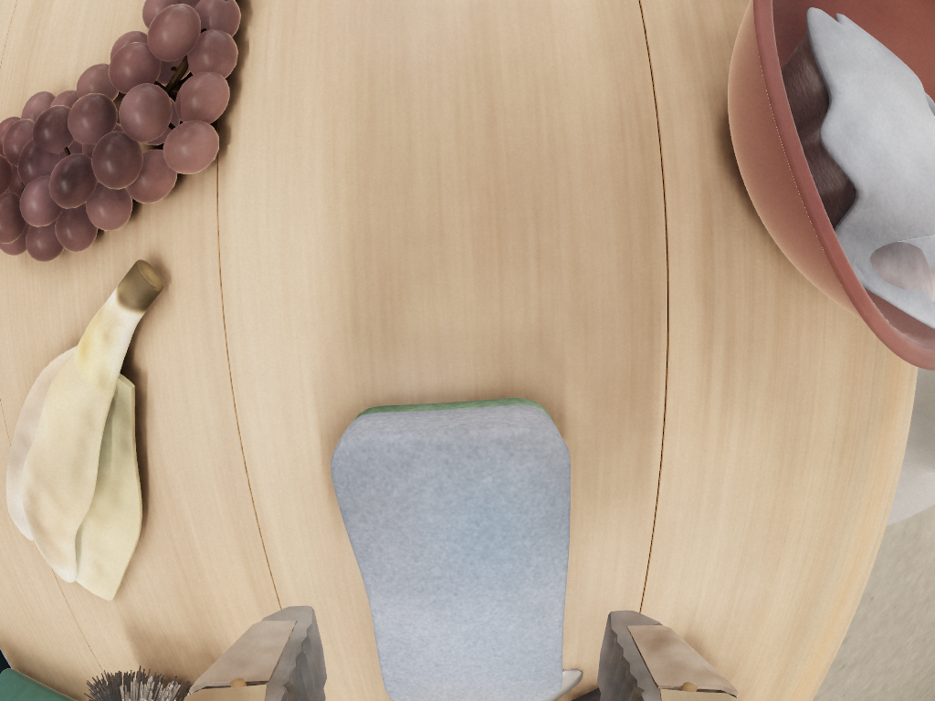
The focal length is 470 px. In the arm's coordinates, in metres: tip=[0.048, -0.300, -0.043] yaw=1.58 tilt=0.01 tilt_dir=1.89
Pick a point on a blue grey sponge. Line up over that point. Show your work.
Blue grey sponge: at (480, 601)
Spot straight below the gripper: (464, 593)
Offset right in the picture ≈ 0.005 m
Offset up in the picture ≈ -0.003 m
Picture right, in the arm's axes = (cos(yaw), sin(yaw)) = (cos(1.58), sin(1.58)) = (-0.009, 1.000)
Picture up, in the arm's axes = (-sin(yaw), cos(yaw)) = (-1.000, -0.009)
Move = offset right × picture right + offset up × picture up = 0.005 × (-0.009, 1.000) + (-0.003) × (-1.000, -0.009) = (0.003, 0.005) m
New position = tip + move = (0.048, -0.300) + (0.003, 0.005) = (0.051, -0.295) m
Length of the move = √(0.003² + 0.005²) = 0.006 m
Lined up before the move (within 0.02 m)? 0.006 < 0.02, so yes
